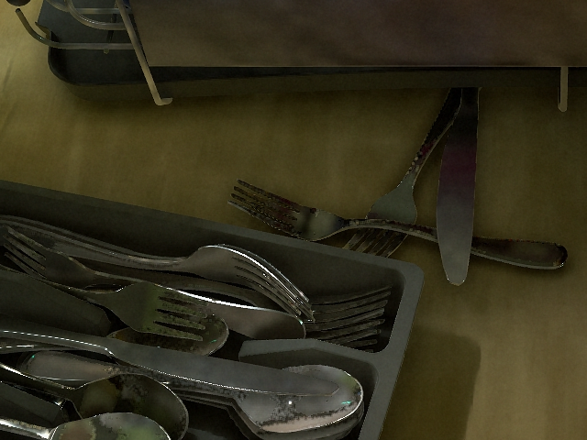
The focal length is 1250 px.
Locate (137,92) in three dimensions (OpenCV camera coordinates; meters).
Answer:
(-0.099, -0.081, 0.787)

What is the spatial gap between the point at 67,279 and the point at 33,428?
9.6cm

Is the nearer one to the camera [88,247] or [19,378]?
[19,378]

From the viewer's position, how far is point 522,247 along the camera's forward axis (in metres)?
0.708

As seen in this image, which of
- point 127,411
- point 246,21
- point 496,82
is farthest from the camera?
point 496,82

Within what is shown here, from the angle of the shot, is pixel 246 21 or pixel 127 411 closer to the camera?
pixel 127 411

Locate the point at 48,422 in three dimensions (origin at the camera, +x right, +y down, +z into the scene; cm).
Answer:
(-12.9, 10.6, 65.6)

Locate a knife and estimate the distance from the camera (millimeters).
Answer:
(263, 380), 634 millimeters

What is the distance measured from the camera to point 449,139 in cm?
74.8

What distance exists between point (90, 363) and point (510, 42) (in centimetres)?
29.1

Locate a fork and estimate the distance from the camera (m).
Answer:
(127,302), 0.692 m

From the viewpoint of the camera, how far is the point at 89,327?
692 millimetres

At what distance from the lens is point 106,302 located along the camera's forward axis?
2.273 ft

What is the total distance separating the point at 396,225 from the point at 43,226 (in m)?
0.205

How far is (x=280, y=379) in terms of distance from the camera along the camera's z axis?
634mm

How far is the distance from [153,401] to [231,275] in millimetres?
88

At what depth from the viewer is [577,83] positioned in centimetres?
74.3

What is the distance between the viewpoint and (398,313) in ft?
2.110

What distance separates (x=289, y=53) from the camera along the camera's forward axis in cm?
72.1
